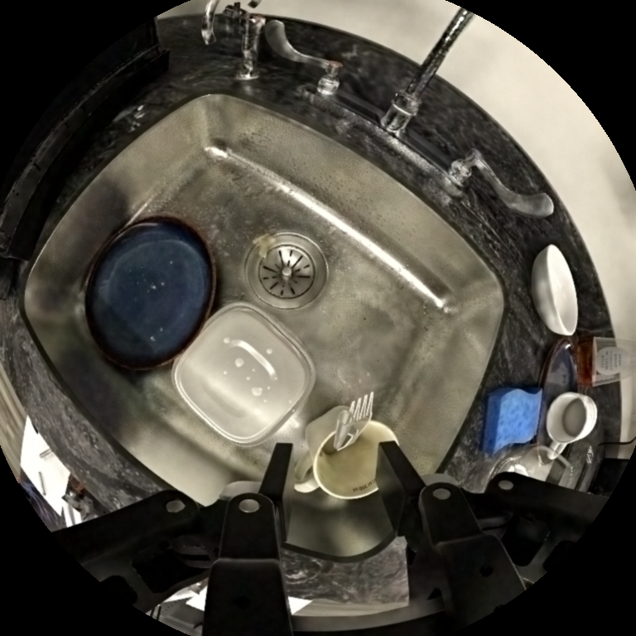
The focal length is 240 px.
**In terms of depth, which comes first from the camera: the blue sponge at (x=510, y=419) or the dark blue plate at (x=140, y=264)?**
The blue sponge

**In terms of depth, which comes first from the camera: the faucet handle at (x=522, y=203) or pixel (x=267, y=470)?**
Pixel (x=267, y=470)

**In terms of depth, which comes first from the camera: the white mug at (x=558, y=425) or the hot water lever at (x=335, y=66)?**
The hot water lever

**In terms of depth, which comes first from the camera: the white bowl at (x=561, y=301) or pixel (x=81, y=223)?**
Pixel (x=81, y=223)

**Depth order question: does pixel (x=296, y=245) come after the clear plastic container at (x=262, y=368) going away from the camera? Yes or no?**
Yes

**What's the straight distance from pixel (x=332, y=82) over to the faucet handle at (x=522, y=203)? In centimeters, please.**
26.7 centimeters

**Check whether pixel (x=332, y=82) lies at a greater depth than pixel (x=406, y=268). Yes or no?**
No

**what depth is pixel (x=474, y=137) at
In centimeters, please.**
20.1 centimeters

